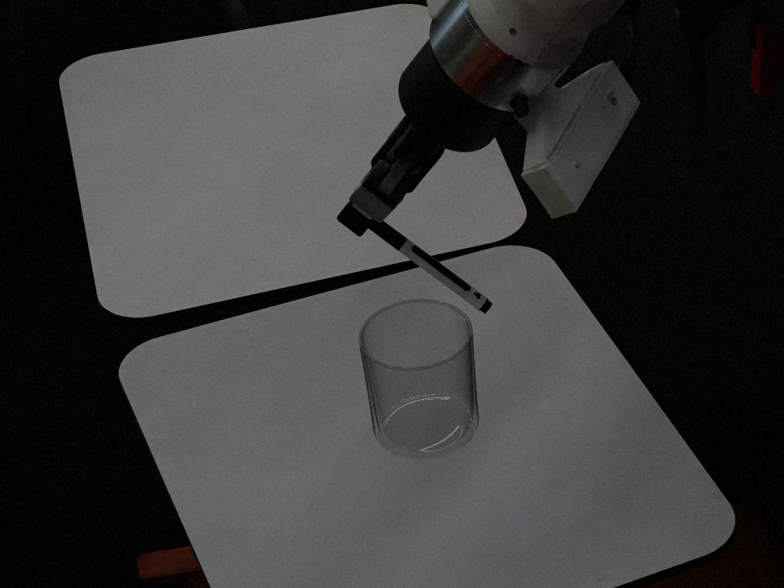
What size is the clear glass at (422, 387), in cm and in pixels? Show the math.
True span ~ 11.7 cm
Edges: (410, 300), (433, 458)
Span in the image = sqrt((433 - 410)**2 + (458 - 300)**2) = 160 px
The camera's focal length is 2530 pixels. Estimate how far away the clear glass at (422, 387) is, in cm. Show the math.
Depth = focal length * true span / span in the image = 2530 * 11.7 / 160 = 185.0 cm
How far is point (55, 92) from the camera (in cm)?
349.6
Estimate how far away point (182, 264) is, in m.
2.052
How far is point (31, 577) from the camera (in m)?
2.705
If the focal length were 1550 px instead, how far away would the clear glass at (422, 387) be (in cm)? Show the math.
Depth = focal length * true span / span in the image = 1550 * 11.7 / 160 = 113.3 cm
